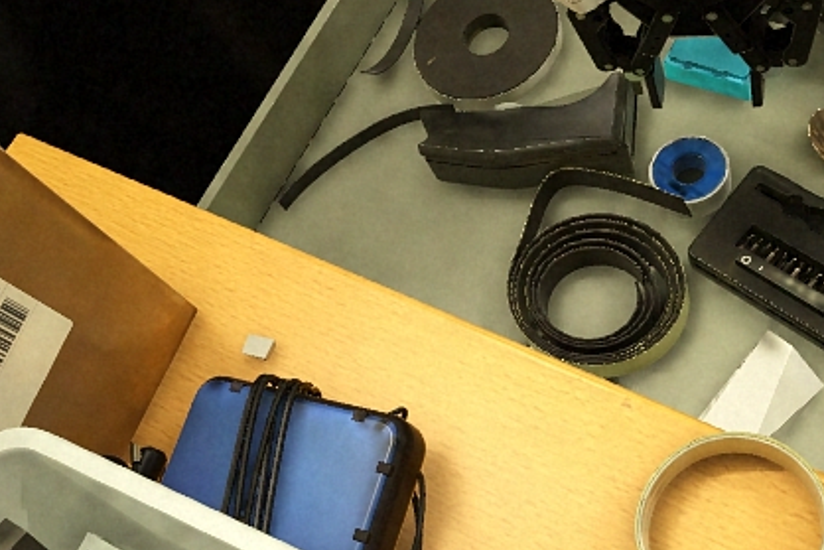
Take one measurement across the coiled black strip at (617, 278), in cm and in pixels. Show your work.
Actual span ≈ 12.7 cm
Endpoints: (518, 242), (689, 305)
Span in the image = √((689 - 518)² + (305 - 242)²) = 182 px
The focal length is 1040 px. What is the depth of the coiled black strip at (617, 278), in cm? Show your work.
Distance = focal length × actual span / span in the image = 1040 × 12.7 / 182 = 72.6 cm
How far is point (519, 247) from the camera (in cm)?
71.0
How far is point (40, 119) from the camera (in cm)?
111.6
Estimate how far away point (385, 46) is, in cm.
84.2
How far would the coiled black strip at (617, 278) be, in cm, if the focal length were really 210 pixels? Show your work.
Distance = focal length × actual span / span in the image = 210 × 12.7 / 182 = 14.7 cm
